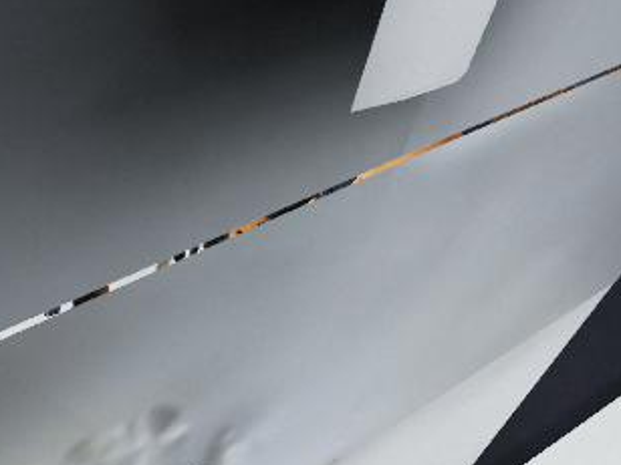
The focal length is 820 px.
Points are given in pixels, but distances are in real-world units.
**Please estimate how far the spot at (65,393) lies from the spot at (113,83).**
The distance separating the spot at (65,393) and the spot at (113,83) is roughly 24.5 cm.

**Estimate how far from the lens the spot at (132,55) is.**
From the lens, the spot at (132,55) is about 36.0 cm away.

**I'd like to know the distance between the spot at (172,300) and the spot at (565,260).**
Measured in 3D, the distance from the spot at (172,300) to the spot at (565,260) is 75.0 cm.

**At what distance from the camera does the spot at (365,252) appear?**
The distance between the camera and the spot at (365,252) comes out to 68.5 cm.

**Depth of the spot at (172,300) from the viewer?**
The spot at (172,300) is at a depth of 53.2 cm.

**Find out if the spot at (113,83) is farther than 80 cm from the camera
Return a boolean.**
false

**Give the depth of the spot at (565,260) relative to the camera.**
Looking through the camera, the spot at (565,260) is about 114.3 cm away.

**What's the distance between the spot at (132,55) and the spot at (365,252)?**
The distance of the spot at (132,55) from the spot at (365,252) is about 36.1 cm.

